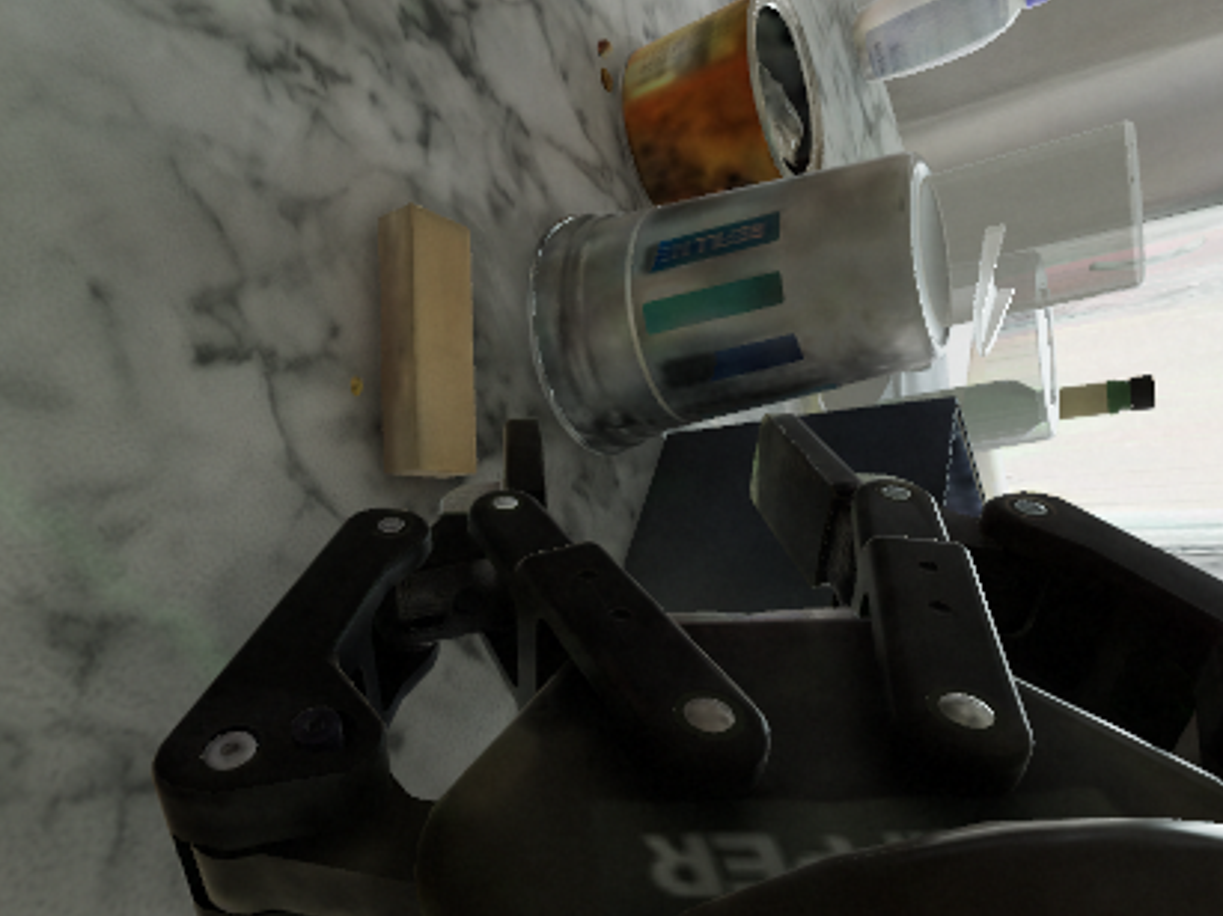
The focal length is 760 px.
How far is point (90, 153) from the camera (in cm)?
16.2
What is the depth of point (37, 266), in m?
0.152
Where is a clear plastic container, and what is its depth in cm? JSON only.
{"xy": [1063, 185], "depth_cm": 19.4}
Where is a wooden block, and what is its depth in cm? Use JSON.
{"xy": [429, 278], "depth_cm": 21.7}
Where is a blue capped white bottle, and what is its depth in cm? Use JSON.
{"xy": [920, 25], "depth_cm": 62.5}
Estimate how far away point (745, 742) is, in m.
0.071
